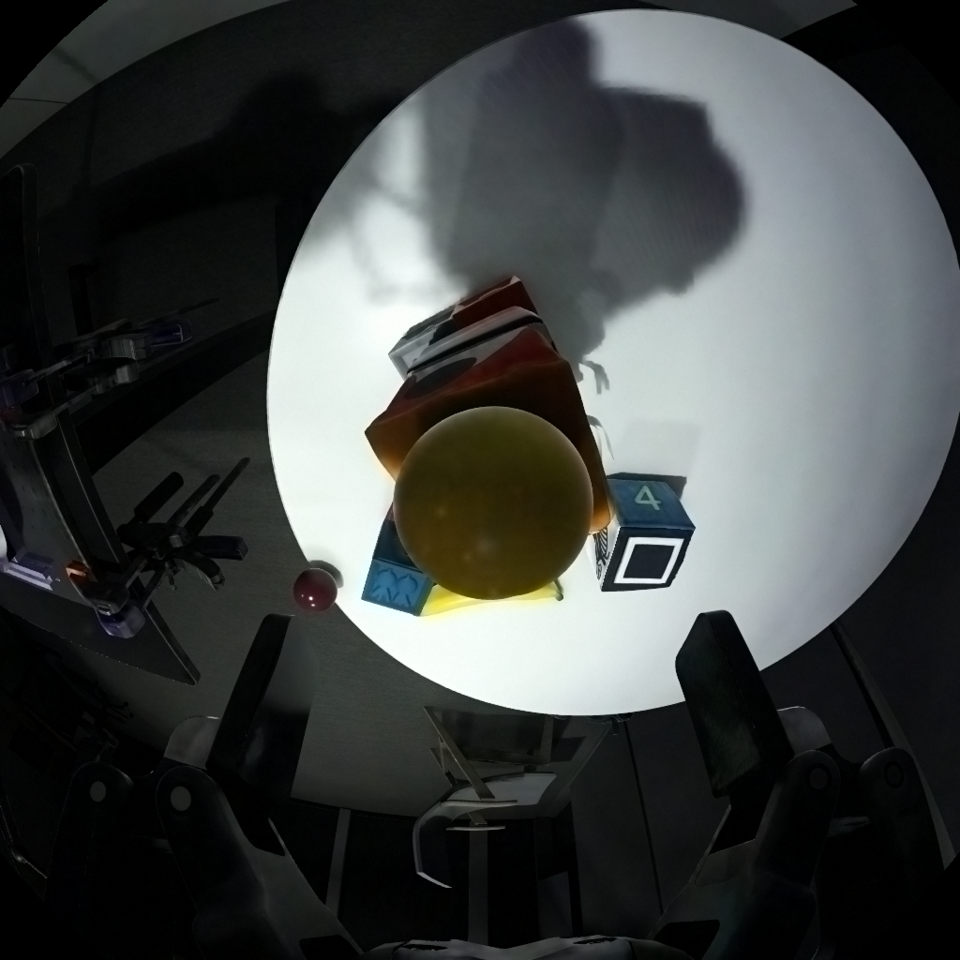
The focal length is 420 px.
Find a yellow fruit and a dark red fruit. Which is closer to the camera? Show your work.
Yellow fruit: at (489, 510), depth: about 10.1 cm
Dark red fruit: at (316, 597), depth: about 43.4 cm
Compare the depths: 10.1 < 43.4
Closer: yellow fruit
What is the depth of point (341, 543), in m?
0.449
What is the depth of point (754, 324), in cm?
31.5
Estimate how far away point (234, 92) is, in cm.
62.8
